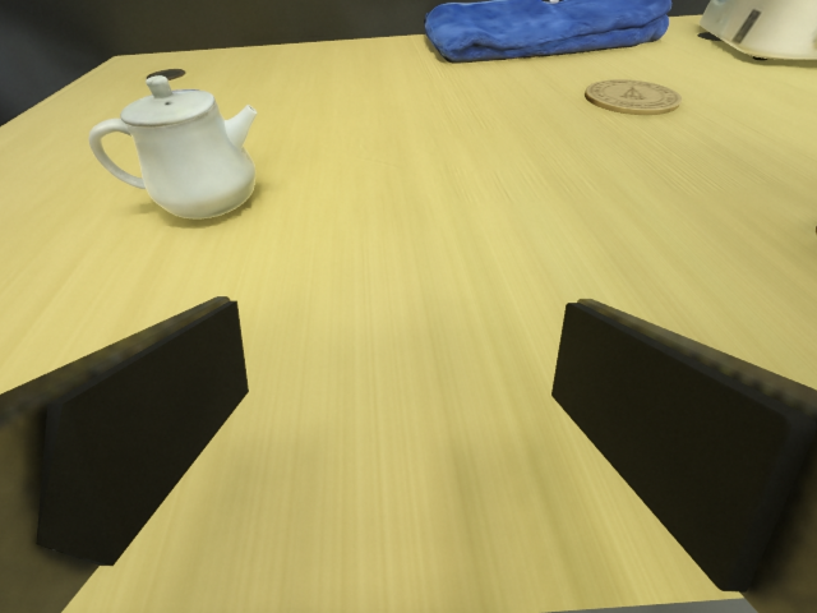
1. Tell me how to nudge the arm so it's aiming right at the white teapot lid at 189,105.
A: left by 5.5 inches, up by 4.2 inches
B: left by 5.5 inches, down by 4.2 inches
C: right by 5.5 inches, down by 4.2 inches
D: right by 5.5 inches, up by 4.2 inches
A
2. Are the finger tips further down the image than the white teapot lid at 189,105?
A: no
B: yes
B
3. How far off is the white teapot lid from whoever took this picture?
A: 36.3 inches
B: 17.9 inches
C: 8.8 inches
C
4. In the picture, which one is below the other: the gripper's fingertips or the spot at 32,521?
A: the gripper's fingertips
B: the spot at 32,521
B
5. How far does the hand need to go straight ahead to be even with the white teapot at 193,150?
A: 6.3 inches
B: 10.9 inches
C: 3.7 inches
A
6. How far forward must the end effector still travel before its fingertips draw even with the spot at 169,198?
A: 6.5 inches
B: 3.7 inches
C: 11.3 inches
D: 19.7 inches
A
